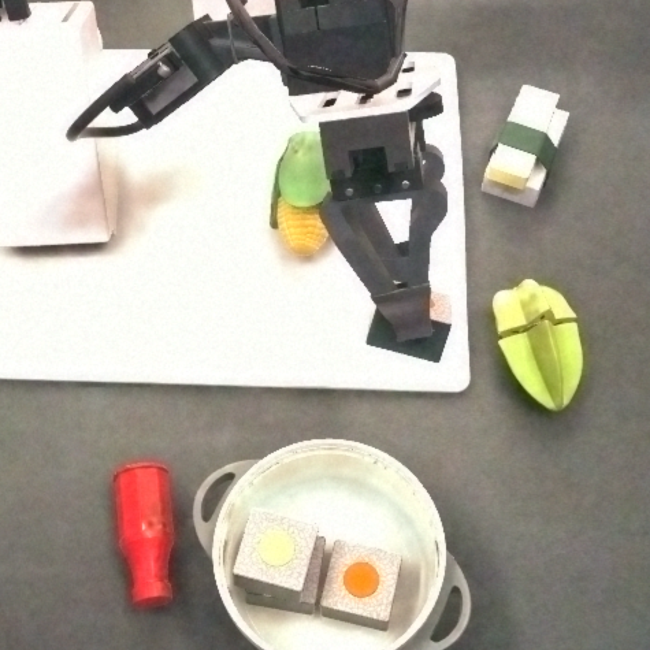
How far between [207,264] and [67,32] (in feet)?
0.548

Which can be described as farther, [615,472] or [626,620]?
[615,472]

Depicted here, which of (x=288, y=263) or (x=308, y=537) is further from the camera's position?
(x=288, y=263)

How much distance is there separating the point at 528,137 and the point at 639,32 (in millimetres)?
170

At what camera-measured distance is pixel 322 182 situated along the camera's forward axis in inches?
25.64

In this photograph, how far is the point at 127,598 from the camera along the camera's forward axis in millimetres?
574

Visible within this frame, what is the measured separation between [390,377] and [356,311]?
49mm

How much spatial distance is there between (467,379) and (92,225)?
0.811 feet

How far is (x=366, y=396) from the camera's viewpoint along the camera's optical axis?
63.3 centimetres

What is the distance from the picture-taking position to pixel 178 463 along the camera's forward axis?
2.006 ft

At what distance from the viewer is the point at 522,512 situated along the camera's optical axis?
59.8 cm

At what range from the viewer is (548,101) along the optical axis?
2.290ft

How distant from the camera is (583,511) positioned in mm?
599

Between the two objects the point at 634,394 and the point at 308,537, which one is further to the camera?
the point at 634,394

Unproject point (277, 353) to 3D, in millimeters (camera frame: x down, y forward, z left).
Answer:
(17, 639, 29)

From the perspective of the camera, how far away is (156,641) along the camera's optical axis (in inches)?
22.18

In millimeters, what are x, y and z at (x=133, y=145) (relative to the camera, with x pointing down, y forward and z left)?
(-123, 715, 131)
